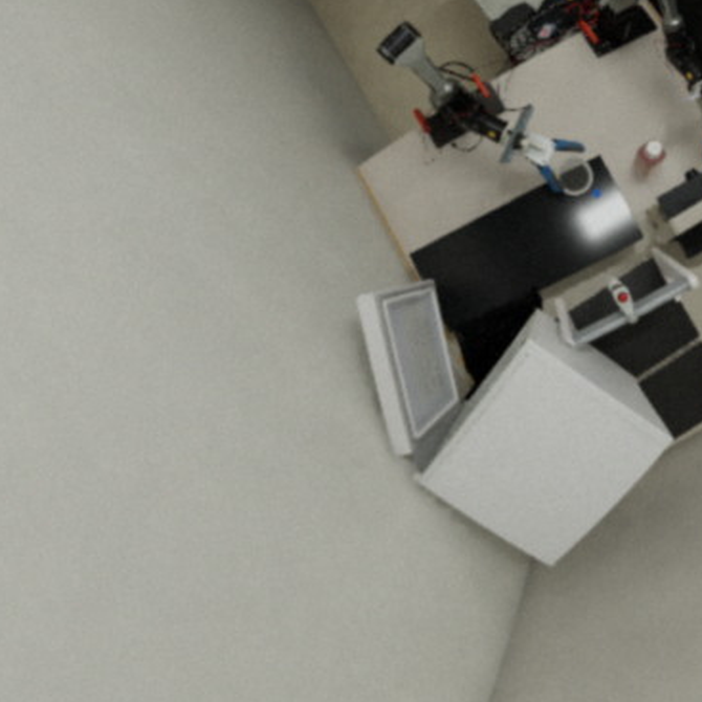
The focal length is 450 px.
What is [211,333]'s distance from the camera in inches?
23.56

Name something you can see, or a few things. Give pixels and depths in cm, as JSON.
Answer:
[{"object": "black raised platform", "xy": [584, 234], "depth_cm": 94.3}, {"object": "incubator", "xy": [504, 458], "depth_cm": 71.5}]

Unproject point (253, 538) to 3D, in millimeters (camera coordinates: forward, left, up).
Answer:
(493, 120, -220)

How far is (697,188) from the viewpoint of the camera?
2.528ft

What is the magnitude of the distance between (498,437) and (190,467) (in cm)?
47.9

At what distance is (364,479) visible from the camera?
0.71 m

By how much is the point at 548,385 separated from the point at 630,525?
20.45 inches

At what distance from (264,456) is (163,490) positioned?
16.3 cm

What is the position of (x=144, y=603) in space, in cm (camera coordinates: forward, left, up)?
(35.3, 20.1, -24.2)

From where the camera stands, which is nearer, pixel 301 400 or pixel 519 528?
pixel 301 400

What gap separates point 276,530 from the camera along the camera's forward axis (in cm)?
52.5

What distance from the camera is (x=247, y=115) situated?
0.94 m

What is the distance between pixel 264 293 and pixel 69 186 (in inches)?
14.03

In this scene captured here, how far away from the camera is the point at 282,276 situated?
79.7 centimetres

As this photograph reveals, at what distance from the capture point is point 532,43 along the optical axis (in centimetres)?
105.6

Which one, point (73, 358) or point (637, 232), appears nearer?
point (73, 358)

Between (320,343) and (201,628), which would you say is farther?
(320,343)

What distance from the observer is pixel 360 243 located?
3.773 feet
